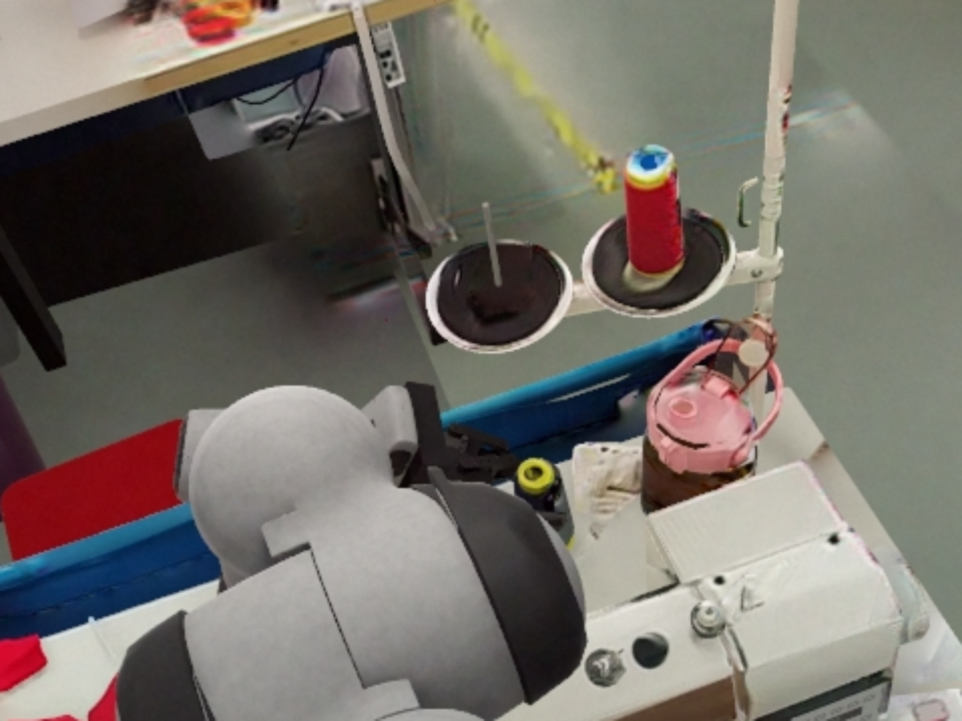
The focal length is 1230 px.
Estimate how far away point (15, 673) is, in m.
1.152
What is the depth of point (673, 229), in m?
0.992
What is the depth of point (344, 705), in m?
0.513
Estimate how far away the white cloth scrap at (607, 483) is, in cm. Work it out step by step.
Actual span ≈ 7.8 cm
Endpoints: (607, 442), (607, 519)
Apparent span = 519 − 442 = 77 px
Distance from the camera = focal length × actual span ÷ apparent span = 1230 × 7.8 ÷ 77 = 124.6 cm
